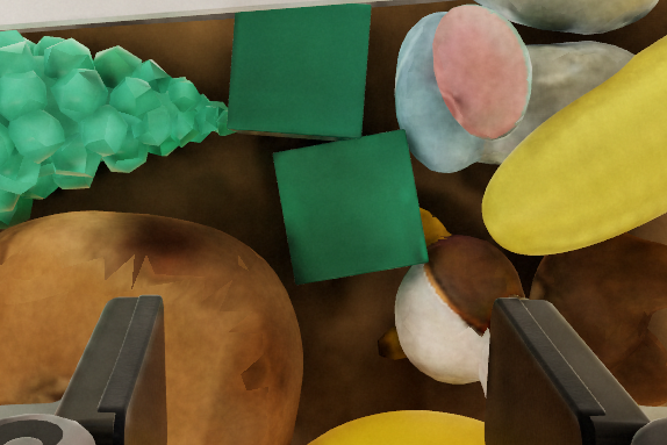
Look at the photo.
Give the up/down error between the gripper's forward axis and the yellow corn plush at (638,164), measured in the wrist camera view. Up by 15 millimetres
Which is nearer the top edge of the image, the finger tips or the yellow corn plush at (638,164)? The yellow corn plush at (638,164)
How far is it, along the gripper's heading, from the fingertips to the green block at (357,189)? About 86 millimetres
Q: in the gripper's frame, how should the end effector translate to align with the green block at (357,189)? Right by 12 millimetres / up by 6 millimetres
